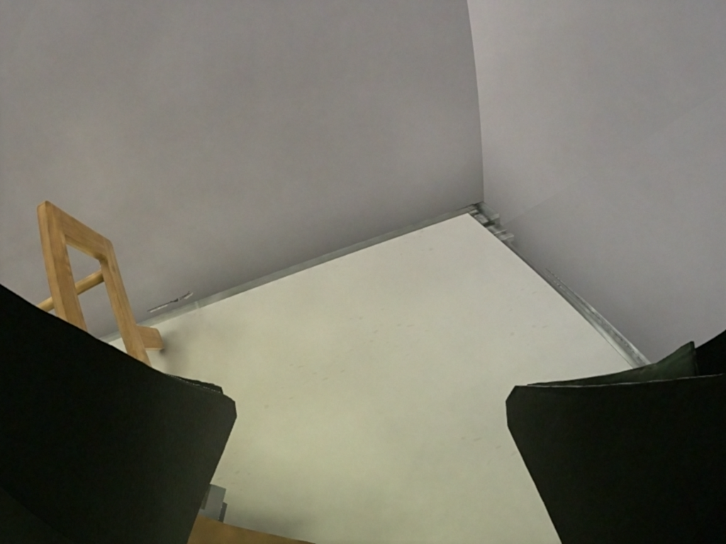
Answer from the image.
From the lens, the wooden rack at (53, 217) is about 10 inches away.
Between the point at (353, 471) and the point at (688, 535), the one lying at greater depth is the point at (353, 471).
The distance separating the point at (366, 295) and the wooden rack at (53, 217) is roughly 14 inches.
